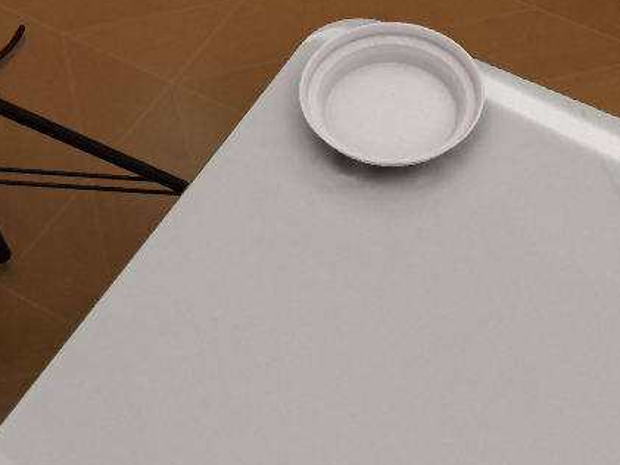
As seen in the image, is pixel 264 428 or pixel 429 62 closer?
pixel 264 428

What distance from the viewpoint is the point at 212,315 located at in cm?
49.7

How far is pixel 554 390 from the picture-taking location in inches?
18.48

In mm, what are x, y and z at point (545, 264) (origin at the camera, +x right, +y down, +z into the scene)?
(110, 15, 506)

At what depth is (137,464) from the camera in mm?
458

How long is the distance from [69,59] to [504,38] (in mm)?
638

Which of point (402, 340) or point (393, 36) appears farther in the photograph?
point (393, 36)

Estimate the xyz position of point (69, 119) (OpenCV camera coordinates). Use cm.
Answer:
(-33.7, -15.8, 155.3)

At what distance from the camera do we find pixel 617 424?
1.508 ft

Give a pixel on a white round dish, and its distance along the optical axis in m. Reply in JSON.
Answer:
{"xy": [411, 80], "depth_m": 0.570}

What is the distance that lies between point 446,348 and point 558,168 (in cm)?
11.6

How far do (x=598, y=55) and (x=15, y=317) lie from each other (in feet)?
2.937

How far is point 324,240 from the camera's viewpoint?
1.698 feet

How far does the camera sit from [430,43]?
56.8cm

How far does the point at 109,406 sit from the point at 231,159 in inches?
5.59

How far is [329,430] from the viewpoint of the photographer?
463 mm

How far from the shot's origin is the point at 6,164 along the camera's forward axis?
1513 mm

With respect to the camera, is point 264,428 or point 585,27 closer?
point 264,428
